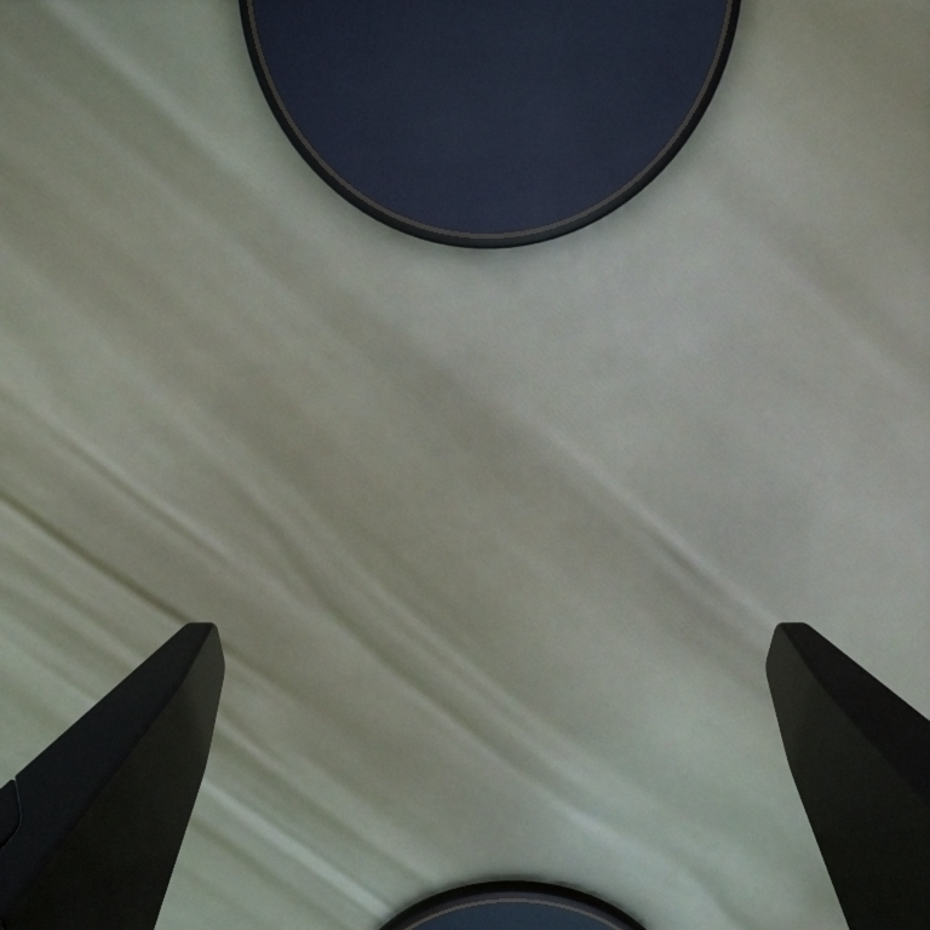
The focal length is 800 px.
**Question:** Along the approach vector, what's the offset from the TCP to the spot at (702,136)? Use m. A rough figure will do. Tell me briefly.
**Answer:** 0.11 metres from the fingertips.

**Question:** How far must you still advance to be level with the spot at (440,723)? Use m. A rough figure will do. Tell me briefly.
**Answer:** Approx. 0.07 metres.

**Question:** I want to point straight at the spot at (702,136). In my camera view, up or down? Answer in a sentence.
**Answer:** That's a move up.

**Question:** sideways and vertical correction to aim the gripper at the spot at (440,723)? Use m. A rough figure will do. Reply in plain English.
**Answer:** Needs 0.01 metres left and 0.10 metres down to point at the spot at (440,723).

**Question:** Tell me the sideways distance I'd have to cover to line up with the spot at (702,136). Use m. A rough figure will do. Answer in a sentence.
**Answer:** My estimate is 0.05 metres right.

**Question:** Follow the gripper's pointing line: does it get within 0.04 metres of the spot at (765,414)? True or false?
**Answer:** false

